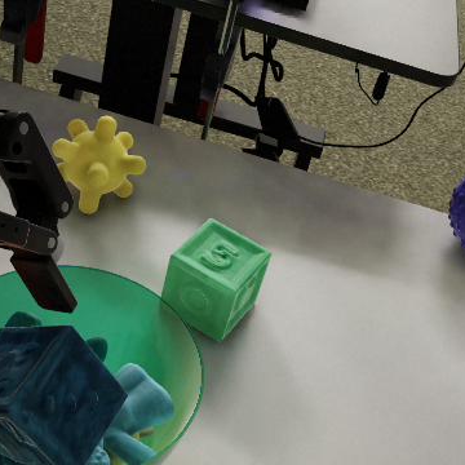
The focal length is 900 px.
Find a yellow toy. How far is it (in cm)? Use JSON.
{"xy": [92, 176], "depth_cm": 67.0}
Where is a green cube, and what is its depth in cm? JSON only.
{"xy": [212, 304], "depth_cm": 63.1}
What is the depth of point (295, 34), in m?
0.797
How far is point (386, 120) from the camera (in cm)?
212.7
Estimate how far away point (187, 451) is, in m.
0.575
